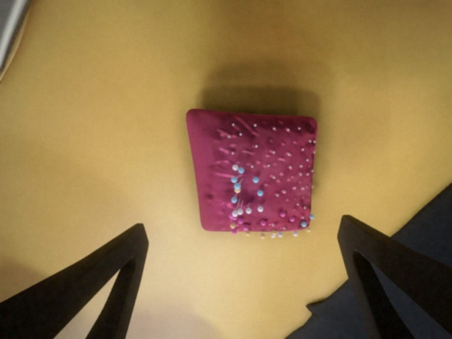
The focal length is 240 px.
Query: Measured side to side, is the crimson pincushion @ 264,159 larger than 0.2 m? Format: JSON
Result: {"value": false}
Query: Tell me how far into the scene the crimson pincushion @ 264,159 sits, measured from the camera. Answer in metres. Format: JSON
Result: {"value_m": 0.149}
